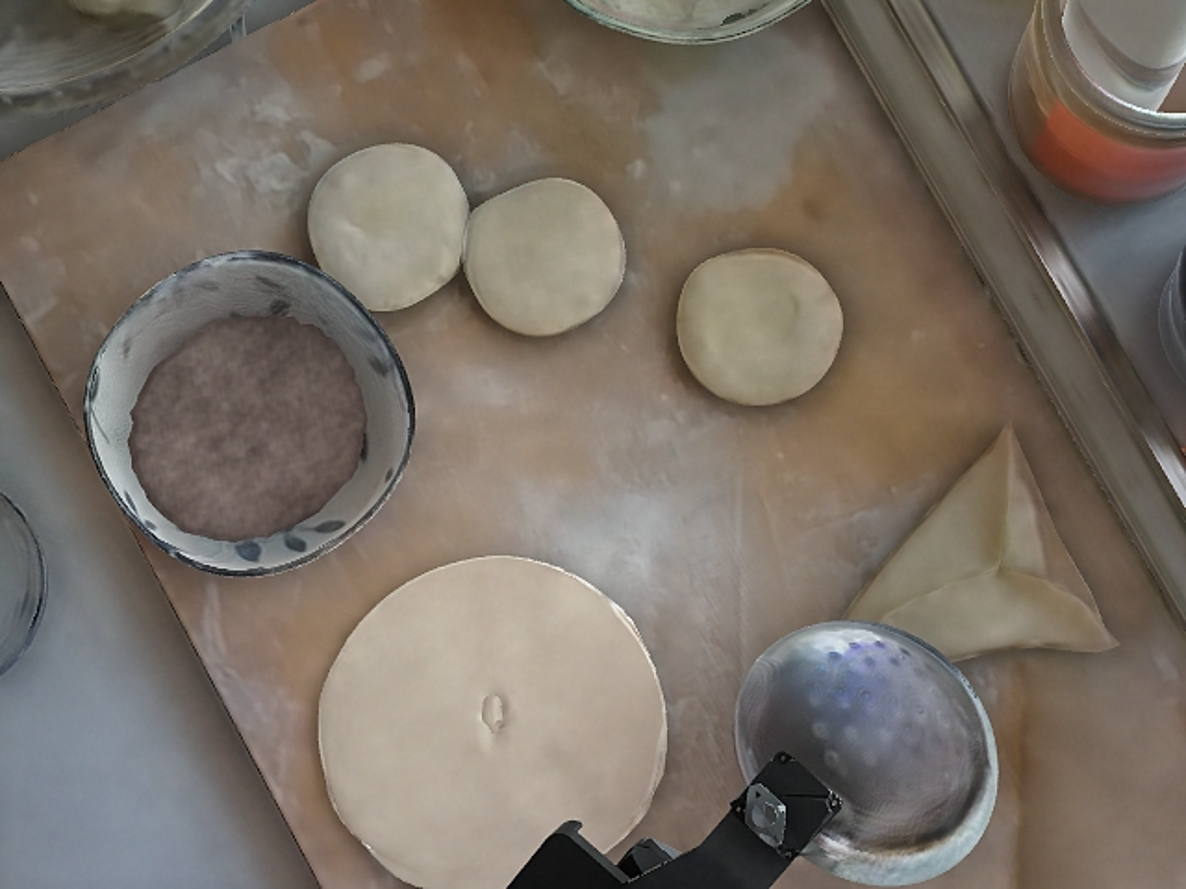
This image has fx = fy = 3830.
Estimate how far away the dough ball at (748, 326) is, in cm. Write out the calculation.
Physical span ≈ 6.1 cm
Opposite edges: (676, 326), (843, 326)
Apparent span = 843 - 676 = 167 px
Distance = focal length * physical span / apparent span = 3830 * 6.1 / 167 = 139.9 cm
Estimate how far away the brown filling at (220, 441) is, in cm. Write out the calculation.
Physical span ≈ 8.7 cm
Opposite edges: (141, 485), (353, 369)
Apparent span = sqrt((353 - 141)^2 + (485 - 369)^2) = 242 px
Distance = focal length * physical span / apparent span = 3830 * 8.7 / 242 = 137.7 cm
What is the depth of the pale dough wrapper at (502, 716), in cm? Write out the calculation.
Physical span ≈ 12.4 cm
Opposite edges: (326, 779), (652, 664)
Apparent span = sqrt((652 - 326)^2 + (779 - 664)^2) = 346 px
Distance = focal length * physical span / apparent span = 3830 * 12.4 / 346 = 137.3 cm
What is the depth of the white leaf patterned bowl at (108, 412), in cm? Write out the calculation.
Physical span ≈ 11.3 cm
Opposite edges: (144, 293), (352, 535)
Apparent span = sqrt((352 - 144)^2 + (535 - 293)^2) = 319 px
Distance = focal length * physical span / apparent span = 3830 * 11.3 / 319 = 135.7 cm
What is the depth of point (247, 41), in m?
1.424
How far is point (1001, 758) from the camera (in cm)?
138.1
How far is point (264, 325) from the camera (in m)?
1.383
